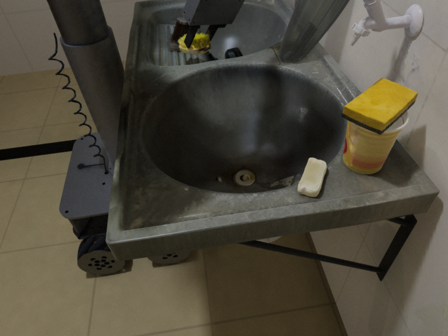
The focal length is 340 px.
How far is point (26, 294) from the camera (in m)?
1.376
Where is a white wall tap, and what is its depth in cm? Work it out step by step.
Location: (415, 13)
Edges: (358, 22), (422, 22)
Span in the image = 422 - 358 = 64 px
Physical span ≈ 10.8 cm
Depth = focal length · physical span / span in the image = 340 · 10.8 / 64 = 57.4 cm
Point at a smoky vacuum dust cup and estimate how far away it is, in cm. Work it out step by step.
Location: (299, 43)
Edges: (292, 13), (322, 36)
Span in the image = √((322 - 292)² + (36 - 13)²) = 38 px
Physical span ≈ 10.0 cm
Depth = focal length · physical span / span in the image = 340 · 10.0 / 38 = 89.5 cm
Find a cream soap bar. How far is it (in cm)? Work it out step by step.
Location: (316, 169)
Edges: (302, 174), (322, 181)
Span in the image = √((322 - 302)² + (181 - 174)²) = 21 px
Physical span ≈ 3.8 cm
Depth = focal length · physical span / span in the image = 340 · 3.8 / 21 = 61.5 cm
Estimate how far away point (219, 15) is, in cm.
91.9
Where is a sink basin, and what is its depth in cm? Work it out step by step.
Location: (225, 99)
Edges: (243, 62), (243, 194)
Span in the image = 194 - 62 = 132 px
Physical span ≈ 37.0 cm
Depth = focal length · physical span / span in the image = 340 · 37.0 / 132 = 95.3 cm
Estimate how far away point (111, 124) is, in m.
1.194
